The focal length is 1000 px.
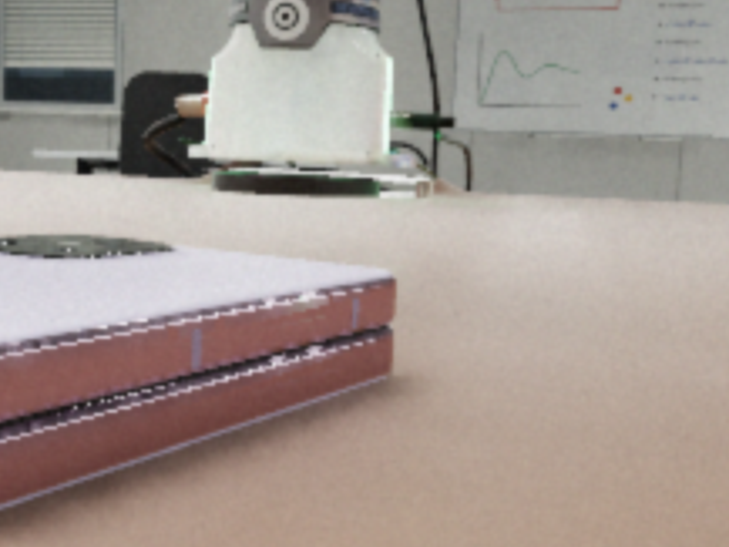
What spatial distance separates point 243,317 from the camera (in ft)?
0.387

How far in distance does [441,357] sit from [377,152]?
60.9 centimetres

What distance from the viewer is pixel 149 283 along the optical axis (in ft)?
0.414

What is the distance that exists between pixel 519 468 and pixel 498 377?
0.047 metres

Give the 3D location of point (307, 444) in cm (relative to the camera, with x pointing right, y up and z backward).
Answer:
(-0.7, -2.0, -11.9)

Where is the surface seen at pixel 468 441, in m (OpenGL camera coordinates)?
(0.012, -0.021, -0.125)

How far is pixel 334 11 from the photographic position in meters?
0.744

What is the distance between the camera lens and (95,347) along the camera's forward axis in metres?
0.097

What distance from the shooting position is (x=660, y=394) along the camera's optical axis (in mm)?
157

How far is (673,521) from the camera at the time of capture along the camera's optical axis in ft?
0.333

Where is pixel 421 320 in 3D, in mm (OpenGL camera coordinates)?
(12, -10, -212)

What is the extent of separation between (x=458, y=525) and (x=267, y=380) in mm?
36

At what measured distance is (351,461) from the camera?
11.3 centimetres

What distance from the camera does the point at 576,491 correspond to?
10.8 centimetres

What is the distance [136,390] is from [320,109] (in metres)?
0.659

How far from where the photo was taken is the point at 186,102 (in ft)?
2.923
